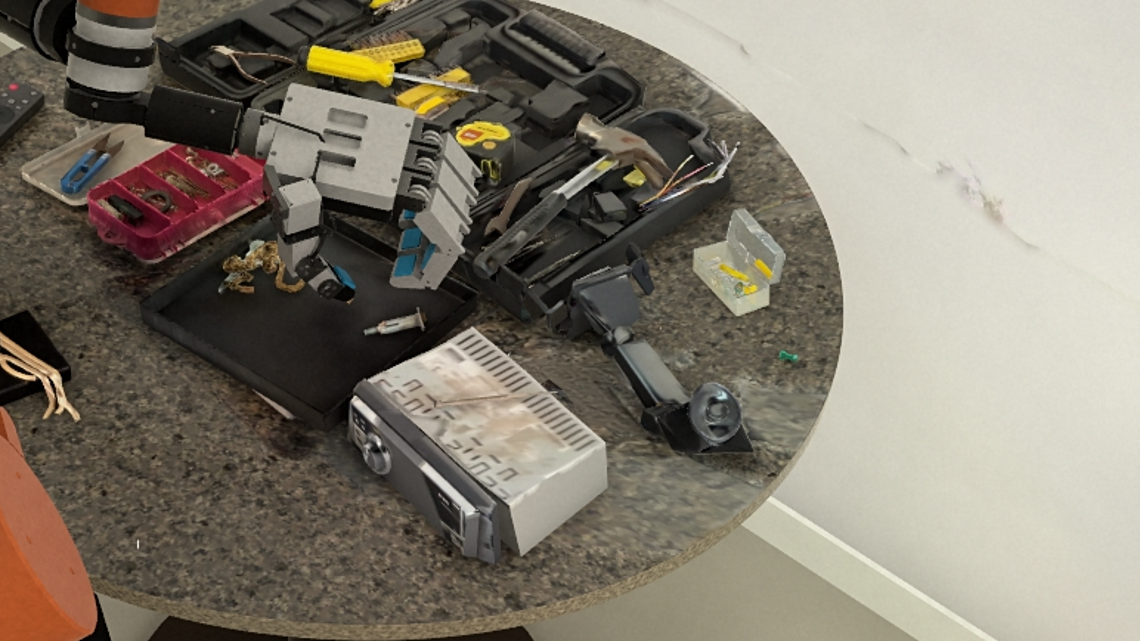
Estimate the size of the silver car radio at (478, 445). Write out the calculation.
Real size ≈ 20.4 cm
Edges: (395, 365), (561, 525)
Apparent size = sqrt((561 - 395)^2 + (525 - 365)^2) = 231 px
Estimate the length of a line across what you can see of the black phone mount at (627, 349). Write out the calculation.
Real size ≈ 19.2 cm
Edges: (581, 277), (696, 454)
Apparent size = sqrt((696 - 581)^2 + (454 - 277)^2) = 211 px
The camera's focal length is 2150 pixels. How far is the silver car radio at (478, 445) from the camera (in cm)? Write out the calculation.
Distance = focal length * real size / apparent size = 2150 * 20.4 / 231 = 189.9 cm
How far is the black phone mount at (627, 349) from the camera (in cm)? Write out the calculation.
Distance = focal length * real size / apparent size = 2150 * 19.2 / 211 = 195.6 cm
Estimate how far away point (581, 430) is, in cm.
183.9
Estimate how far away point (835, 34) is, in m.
2.384
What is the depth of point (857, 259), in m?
2.518
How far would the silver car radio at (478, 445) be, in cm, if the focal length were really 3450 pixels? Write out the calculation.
Distance = focal length * real size / apparent size = 3450 * 20.4 / 231 = 304.7 cm
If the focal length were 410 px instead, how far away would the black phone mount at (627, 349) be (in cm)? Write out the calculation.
Distance = focal length * real size / apparent size = 410 * 19.2 / 211 = 37.3 cm
